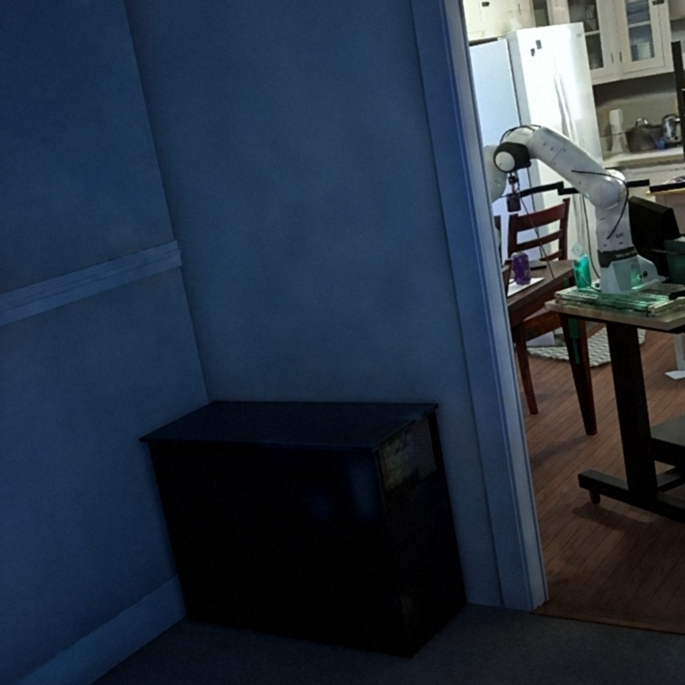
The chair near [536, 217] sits 5.01 meters from the camera.
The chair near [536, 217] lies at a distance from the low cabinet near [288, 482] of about 2.26 meters.
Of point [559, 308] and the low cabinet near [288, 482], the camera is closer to the low cabinet near [288, 482].
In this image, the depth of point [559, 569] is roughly 3.60 meters.
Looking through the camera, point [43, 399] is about 3.28 meters away.
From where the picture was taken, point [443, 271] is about 3.19 meters away.
